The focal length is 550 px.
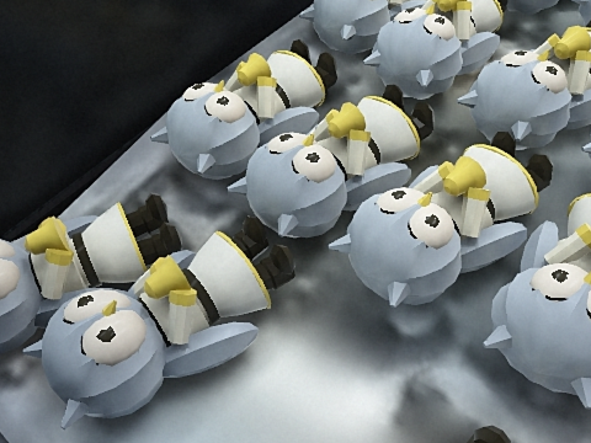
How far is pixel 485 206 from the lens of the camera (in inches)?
5.18

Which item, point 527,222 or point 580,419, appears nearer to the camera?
point 580,419

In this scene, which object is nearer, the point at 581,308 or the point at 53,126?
the point at 581,308

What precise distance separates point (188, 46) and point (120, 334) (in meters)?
0.11

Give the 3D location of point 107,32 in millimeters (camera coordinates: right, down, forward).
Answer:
(-55, -55, 164)

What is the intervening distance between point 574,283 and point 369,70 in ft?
0.36

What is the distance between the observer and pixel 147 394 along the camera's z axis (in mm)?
118

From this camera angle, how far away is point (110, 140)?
0.595ft

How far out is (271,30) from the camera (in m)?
0.21

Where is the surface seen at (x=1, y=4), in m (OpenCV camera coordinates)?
(-0.073, -0.054, 0.140)

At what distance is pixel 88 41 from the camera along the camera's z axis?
0.16 m

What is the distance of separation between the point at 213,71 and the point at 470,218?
0.11m

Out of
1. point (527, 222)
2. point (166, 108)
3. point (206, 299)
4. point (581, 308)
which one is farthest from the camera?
point (166, 108)

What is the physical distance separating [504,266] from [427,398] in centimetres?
4.3

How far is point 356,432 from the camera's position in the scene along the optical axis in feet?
0.40

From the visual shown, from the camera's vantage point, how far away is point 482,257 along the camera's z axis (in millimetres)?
134

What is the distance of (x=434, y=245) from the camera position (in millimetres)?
121

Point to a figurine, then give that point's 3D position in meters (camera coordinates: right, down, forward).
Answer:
[510, 96], at (0.059, -0.034, 0.150)
